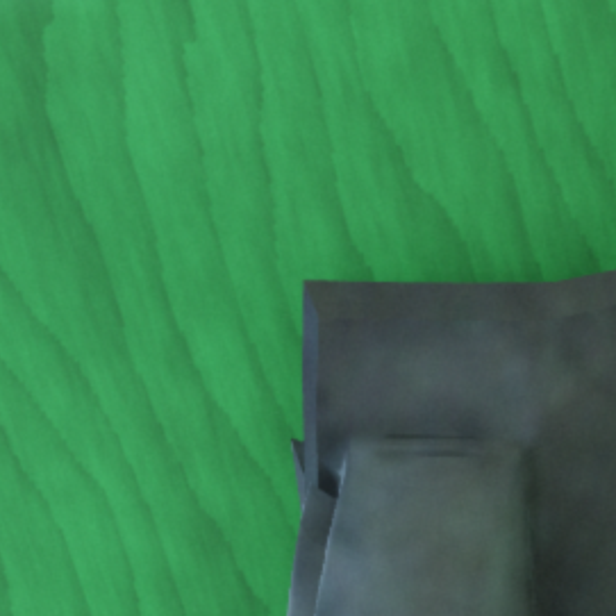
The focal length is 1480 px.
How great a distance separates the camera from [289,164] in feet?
0.39

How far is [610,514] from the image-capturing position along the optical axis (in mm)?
87

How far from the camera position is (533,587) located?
82mm

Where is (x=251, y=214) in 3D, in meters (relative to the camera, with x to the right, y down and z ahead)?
(-0.005, -0.008, 0.121)

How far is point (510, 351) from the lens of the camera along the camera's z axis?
0.08 metres

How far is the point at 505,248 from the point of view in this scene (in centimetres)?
11.8

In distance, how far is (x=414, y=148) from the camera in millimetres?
117

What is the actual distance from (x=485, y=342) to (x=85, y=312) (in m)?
0.05

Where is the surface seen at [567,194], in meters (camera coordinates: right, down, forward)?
(0.020, -0.009, 0.116)

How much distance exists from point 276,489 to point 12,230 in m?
0.03

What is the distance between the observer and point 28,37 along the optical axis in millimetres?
119

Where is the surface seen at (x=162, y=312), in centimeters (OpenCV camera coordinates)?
(-1.2, 0.0, 12.5)

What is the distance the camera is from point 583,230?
0.12 metres

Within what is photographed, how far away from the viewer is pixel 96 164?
12.2cm
